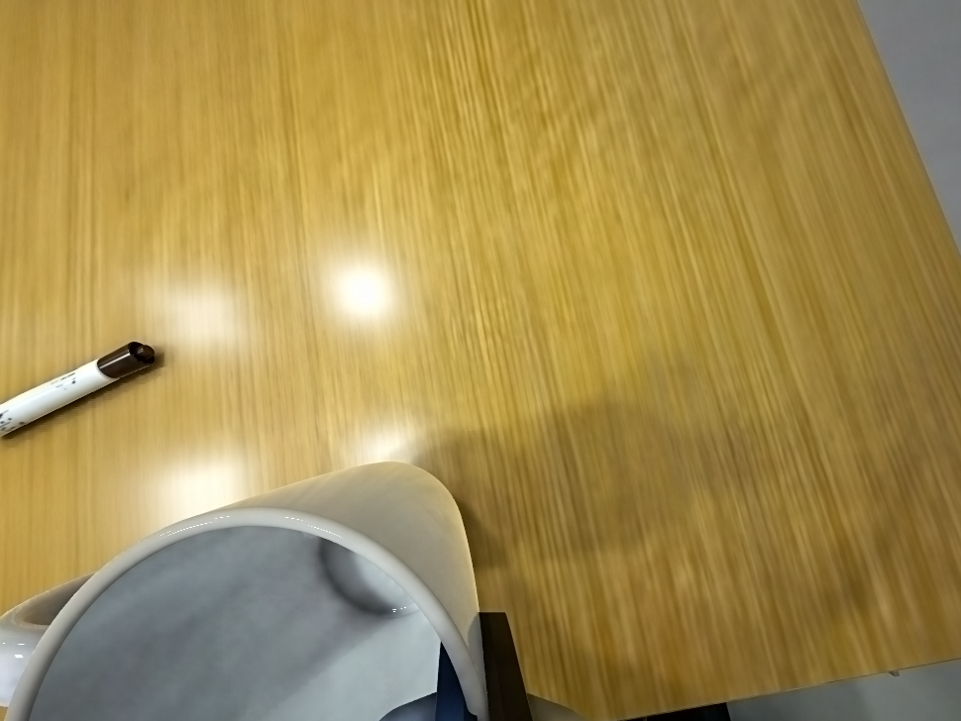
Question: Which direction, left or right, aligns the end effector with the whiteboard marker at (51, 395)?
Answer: left

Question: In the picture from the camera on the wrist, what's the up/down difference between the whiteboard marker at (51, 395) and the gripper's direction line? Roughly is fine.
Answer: up 8 cm

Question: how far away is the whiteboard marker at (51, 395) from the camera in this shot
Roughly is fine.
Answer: 21 cm

